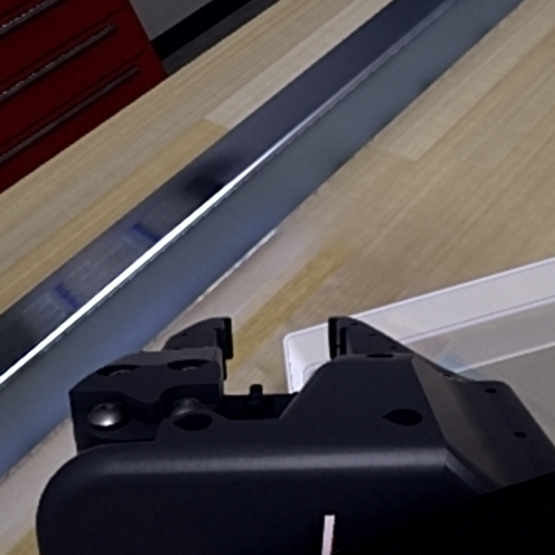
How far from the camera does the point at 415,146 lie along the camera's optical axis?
15.87 inches

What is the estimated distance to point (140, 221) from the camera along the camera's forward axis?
1.182 feet

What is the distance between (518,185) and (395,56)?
0.129 m

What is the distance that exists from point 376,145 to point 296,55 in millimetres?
185

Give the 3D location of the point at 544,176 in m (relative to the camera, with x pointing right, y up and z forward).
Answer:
(0.156, 0.059, 0.345)

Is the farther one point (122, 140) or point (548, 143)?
point (122, 140)

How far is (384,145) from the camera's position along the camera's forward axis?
0.416 meters

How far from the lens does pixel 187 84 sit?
588mm

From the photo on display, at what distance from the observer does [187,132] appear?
1.712 ft

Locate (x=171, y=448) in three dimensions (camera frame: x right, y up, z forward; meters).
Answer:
(-0.012, -0.019, 0.068)

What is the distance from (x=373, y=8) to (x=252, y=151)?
0.944ft

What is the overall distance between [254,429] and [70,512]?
22 millimetres

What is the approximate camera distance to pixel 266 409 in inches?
3.73

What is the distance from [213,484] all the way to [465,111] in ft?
1.302

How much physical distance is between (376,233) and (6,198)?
1.188ft

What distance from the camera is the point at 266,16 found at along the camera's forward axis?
639 millimetres

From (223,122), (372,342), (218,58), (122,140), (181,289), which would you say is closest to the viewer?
(372,342)

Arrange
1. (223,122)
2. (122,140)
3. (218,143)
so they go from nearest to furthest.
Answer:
(218,143), (223,122), (122,140)

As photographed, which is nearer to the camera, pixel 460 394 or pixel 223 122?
pixel 460 394

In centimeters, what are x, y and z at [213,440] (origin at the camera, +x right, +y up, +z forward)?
(-0.7, -1.8, 6.9)

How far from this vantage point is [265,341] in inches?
13.12

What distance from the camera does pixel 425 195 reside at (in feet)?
1.208

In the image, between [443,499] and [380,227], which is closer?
[443,499]
